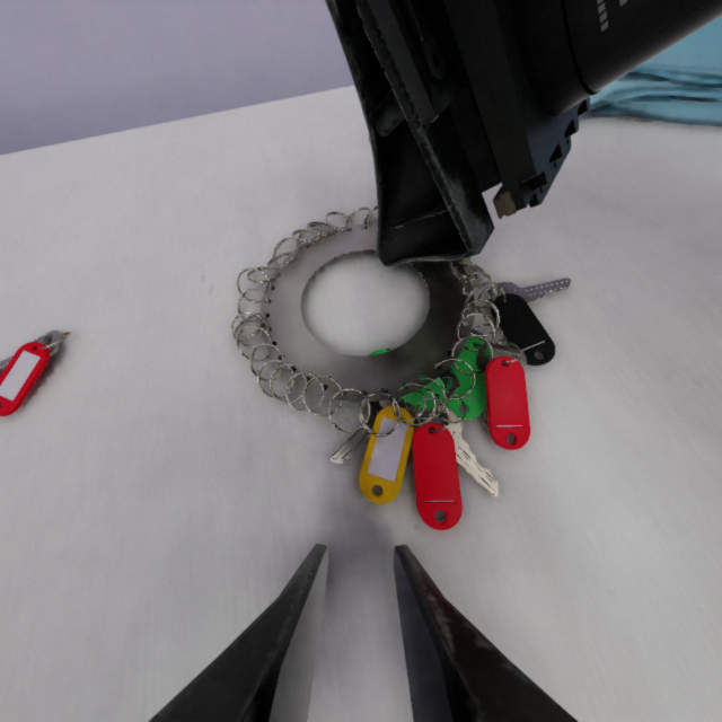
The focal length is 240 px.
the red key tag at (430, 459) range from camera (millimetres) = 121
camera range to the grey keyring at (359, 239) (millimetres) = 178
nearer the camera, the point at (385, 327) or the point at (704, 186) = point at (385, 327)
